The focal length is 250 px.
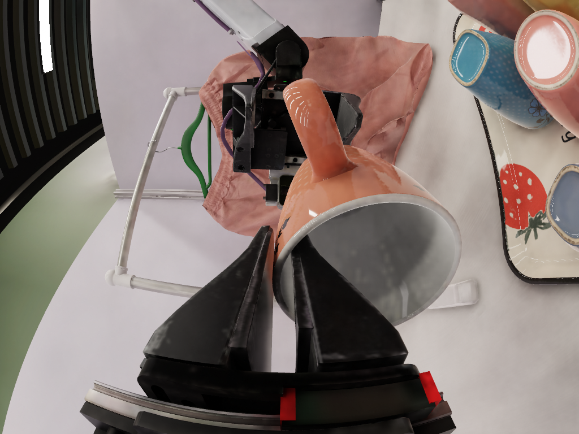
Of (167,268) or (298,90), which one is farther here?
(167,268)

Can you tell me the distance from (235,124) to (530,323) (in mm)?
381

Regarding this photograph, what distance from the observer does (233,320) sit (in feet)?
0.187

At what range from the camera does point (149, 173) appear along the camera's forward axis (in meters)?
0.876

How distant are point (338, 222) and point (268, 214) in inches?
15.58

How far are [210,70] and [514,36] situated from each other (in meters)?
0.761

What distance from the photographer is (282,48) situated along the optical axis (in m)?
0.281

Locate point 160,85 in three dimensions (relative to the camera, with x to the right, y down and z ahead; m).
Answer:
(-0.421, -0.428, 0.679)

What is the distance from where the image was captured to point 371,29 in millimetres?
595

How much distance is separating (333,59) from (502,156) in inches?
14.83

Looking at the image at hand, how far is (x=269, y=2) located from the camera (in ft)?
1.793

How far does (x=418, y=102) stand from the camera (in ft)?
1.309

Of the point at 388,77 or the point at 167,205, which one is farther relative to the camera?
the point at 167,205

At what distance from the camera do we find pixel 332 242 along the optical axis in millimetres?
172

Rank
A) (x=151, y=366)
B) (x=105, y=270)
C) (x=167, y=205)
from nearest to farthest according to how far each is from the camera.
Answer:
(x=151, y=366) → (x=105, y=270) → (x=167, y=205)

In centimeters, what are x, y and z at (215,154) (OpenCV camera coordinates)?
(-26.0, -21.9, 84.8)

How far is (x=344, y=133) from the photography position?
21.7 cm

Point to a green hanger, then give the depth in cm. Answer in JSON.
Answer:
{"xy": [190, 163], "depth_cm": 52.3}
